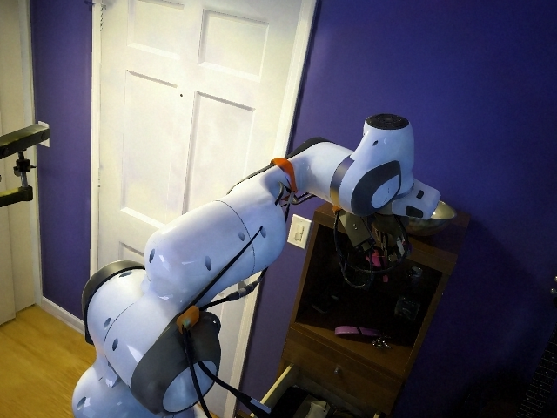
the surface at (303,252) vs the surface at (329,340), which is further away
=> surface at (303,252)
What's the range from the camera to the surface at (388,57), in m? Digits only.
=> 1.35
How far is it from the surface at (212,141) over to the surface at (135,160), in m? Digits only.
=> 0.47
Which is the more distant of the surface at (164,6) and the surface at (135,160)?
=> surface at (135,160)
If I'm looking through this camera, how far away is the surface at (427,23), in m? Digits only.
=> 1.27
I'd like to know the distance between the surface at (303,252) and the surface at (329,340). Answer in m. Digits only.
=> 0.49
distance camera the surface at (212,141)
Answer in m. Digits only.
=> 1.78
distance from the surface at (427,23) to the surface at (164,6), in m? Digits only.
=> 1.03
